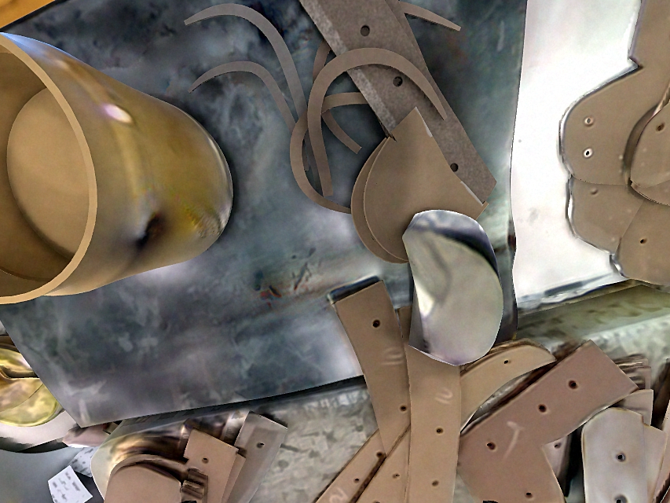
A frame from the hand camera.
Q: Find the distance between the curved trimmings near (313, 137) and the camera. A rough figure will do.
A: Depth: 0.13 m.
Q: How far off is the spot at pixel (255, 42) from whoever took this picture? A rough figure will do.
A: 0.13 m.
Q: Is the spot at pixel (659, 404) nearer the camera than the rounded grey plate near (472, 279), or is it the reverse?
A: The rounded grey plate near (472, 279) is nearer the lens.
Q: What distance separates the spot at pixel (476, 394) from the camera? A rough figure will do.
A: 0.16 m or so.
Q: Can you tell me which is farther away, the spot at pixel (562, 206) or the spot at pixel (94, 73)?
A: The spot at pixel (562, 206), by depth.
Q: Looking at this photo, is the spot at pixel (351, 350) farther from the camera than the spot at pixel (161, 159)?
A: Yes
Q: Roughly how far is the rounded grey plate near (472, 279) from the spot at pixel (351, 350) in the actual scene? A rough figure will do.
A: Around 0.09 m.
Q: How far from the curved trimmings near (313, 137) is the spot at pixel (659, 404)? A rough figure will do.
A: Best guess: 0.29 m.
